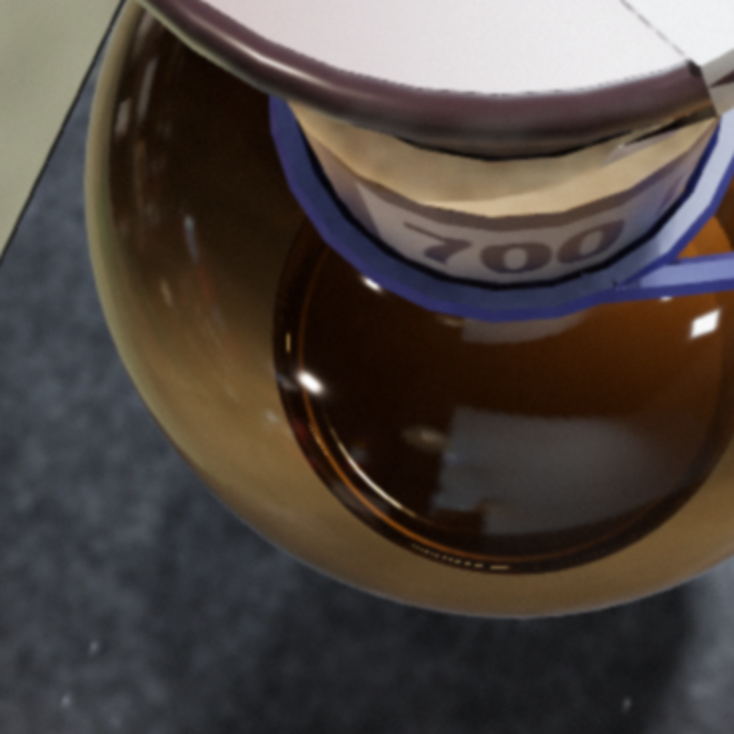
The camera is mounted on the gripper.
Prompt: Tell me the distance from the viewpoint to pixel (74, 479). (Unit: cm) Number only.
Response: 30.1

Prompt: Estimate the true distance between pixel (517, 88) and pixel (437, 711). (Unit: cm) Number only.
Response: 24.7

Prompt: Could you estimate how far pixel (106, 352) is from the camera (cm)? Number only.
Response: 30.4

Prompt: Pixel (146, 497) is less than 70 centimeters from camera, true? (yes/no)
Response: Yes.

